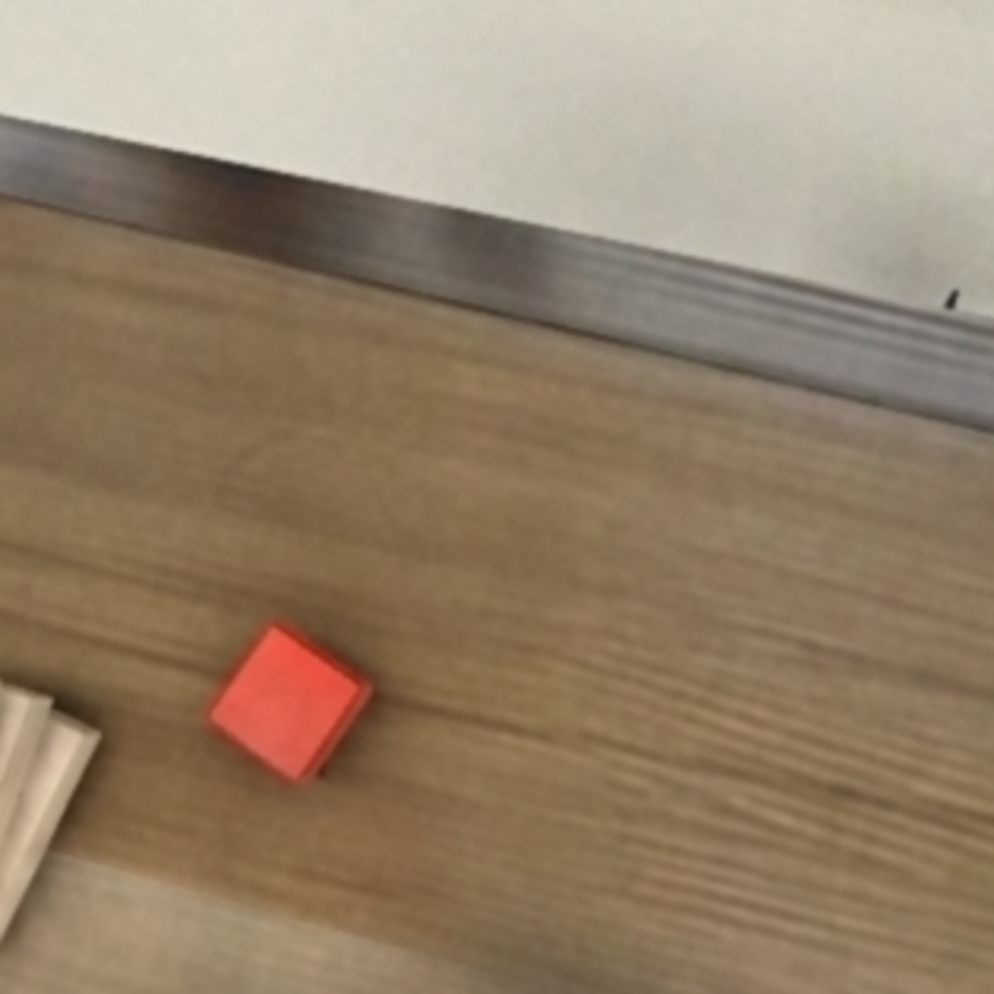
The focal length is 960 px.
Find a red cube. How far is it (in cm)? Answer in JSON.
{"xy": [310, 698], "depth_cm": 23.7}
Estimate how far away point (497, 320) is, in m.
0.285
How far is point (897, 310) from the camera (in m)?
0.278
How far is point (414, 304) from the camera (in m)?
0.286
